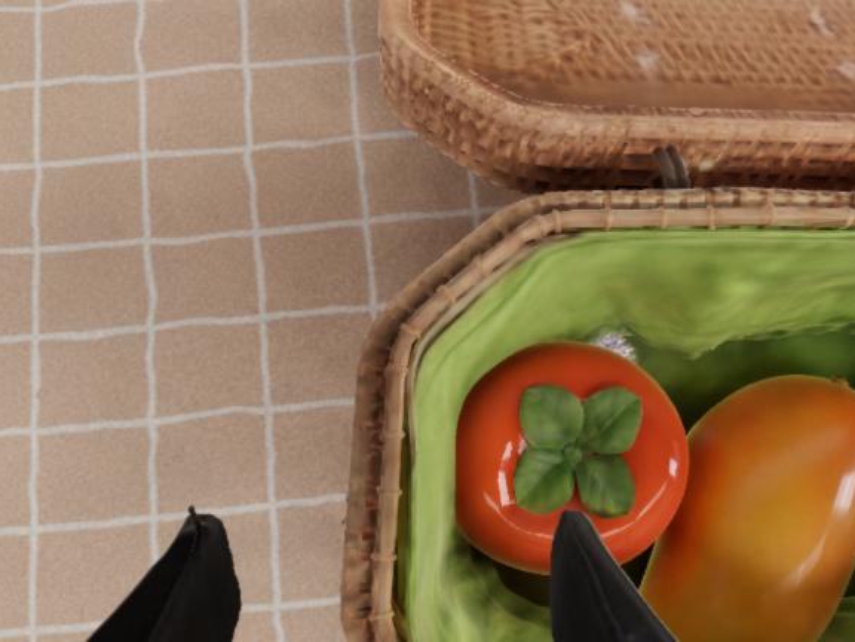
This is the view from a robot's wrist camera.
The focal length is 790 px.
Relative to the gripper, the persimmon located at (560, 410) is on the right.
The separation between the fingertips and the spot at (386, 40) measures 17.7 cm.
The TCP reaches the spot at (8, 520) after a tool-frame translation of 16.0 cm left, 11.1 cm down and 12.8 cm forward.
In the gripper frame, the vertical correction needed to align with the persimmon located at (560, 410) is 3.9 cm down.
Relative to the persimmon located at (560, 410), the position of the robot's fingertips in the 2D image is lower.
